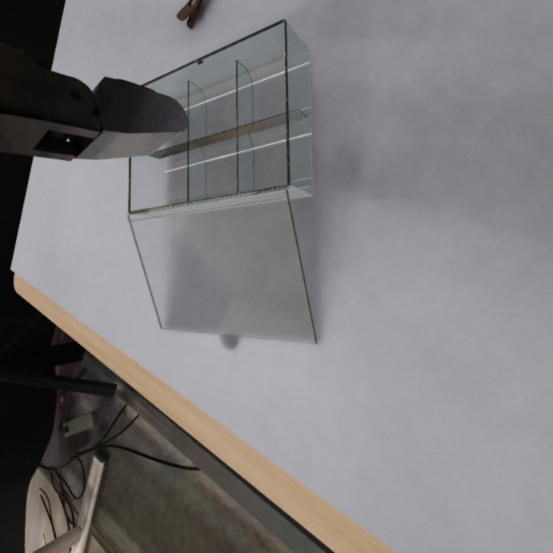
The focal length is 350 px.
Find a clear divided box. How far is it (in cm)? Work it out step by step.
Position in the image: (190, 206)
Edge pixels: (217, 49), (224, 347)
Span in pixels = √((224 − 217)² + (347 − 49)²) = 298 px
True span ≈ 25.8 cm
Distance = focal length × true span ÷ span in pixels = 350 × 25.8 ÷ 298 = 30.3 cm
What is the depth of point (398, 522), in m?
0.234
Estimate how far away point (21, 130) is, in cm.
14.4
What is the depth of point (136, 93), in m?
0.178
